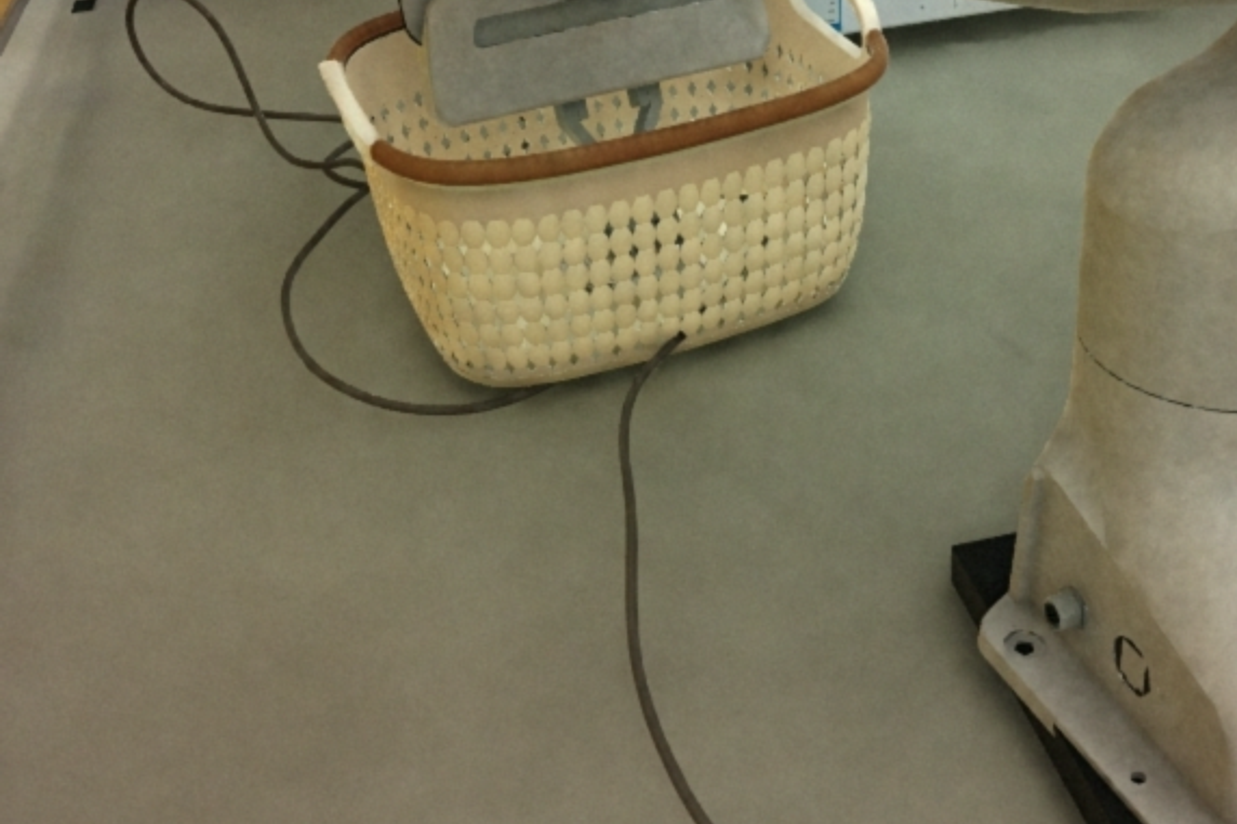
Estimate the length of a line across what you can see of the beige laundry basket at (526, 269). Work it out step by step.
Real span ~ 26.6 cm
Edges: (376, 211), (869, 132)
Span in pixels = sqrt((869 - 376)**2 + (211 - 132)**2) = 499 px
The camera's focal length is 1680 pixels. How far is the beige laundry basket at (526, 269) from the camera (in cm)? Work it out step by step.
Distance = focal length * real span / span in pixels = 1680 * 26.6 / 499 = 89.6 cm
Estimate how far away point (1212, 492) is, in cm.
60.9
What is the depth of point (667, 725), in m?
0.699
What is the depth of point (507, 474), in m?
0.852
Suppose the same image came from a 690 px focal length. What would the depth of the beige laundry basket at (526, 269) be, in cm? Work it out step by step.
Distance = focal length * real span / span in pixels = 690 * 26.6 / 499 = 36.8 cm
